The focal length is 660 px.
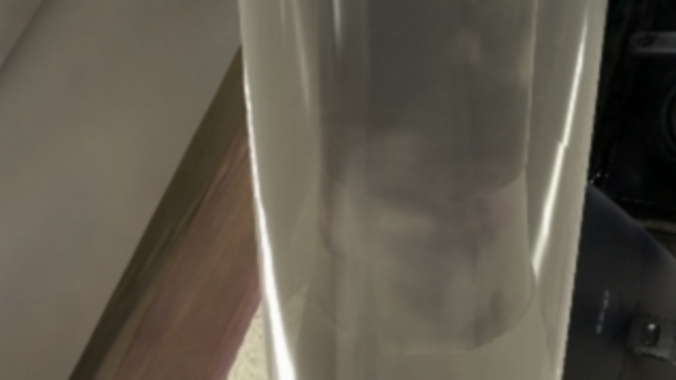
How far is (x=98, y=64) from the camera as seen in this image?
0.37 meters

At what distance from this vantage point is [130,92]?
33.0cm

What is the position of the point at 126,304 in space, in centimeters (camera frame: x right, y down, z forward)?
(-7.8, 4.1, 26.8)

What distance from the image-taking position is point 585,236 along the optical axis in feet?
1.81

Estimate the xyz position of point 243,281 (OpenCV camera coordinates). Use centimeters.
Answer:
(-3.9, 3.8, 30.3)

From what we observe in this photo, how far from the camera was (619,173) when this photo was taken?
2.582 ft

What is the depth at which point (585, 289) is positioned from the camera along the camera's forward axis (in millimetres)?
554

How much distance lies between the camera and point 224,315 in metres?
0.30

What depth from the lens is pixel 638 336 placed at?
60.3cm

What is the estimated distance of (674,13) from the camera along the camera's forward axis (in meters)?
0.81

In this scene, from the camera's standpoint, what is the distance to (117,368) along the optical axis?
27.1cm

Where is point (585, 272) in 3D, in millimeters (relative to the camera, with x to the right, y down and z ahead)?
(210, 68, 552)
